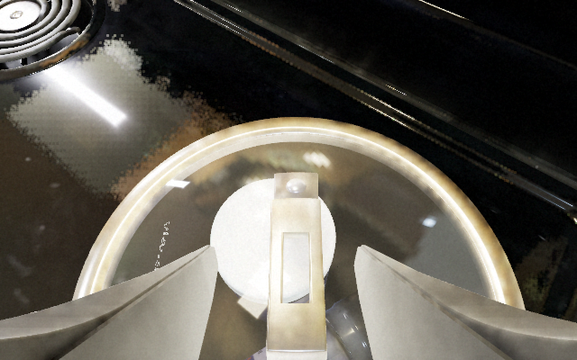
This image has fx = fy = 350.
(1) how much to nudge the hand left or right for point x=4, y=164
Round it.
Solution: Left 26 cm
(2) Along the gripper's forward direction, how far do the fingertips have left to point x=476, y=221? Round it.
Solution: 3 cm
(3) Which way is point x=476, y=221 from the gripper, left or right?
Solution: Right
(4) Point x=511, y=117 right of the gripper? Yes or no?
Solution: Yes
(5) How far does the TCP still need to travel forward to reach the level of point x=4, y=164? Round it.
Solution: 18 cm
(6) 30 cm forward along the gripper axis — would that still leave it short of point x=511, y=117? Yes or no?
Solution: No
